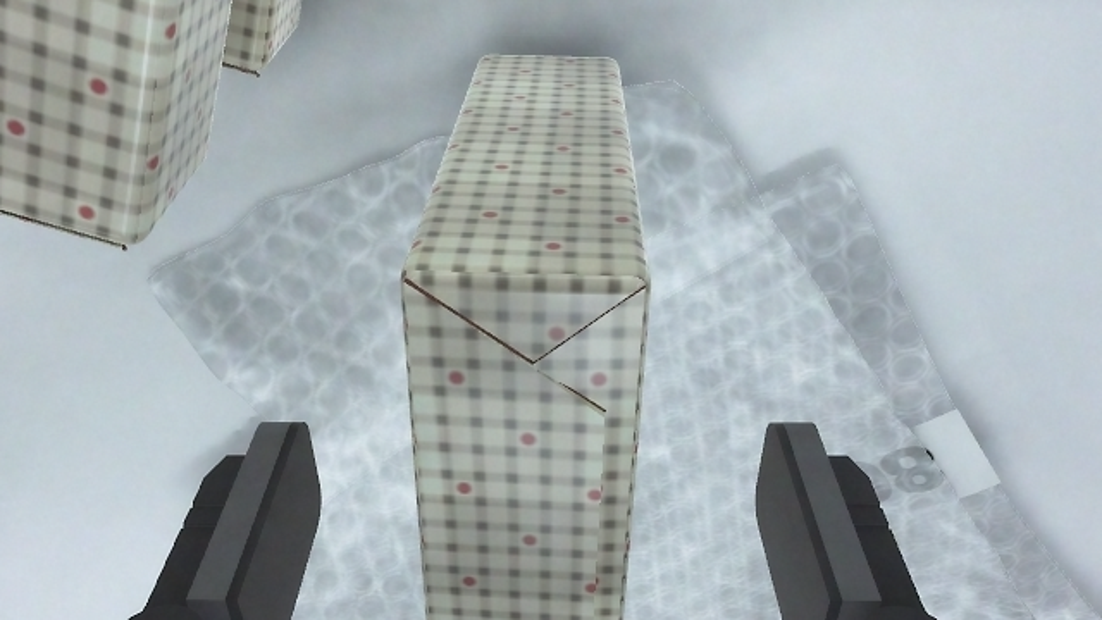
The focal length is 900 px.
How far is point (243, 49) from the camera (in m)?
0.167
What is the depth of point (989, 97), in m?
0.207
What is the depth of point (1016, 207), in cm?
22.3
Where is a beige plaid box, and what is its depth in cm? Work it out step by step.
Position in the image: (515, 434)
Edge pixels: (405, 337), (646, 337)
Apparent size = 646 − 405 = 241 px
Physical size ≈ 3.0 cm
Depth = focal length × physical size ÷ apparent size = 900 × 3.0 ÷ 241 = 11.2 cm
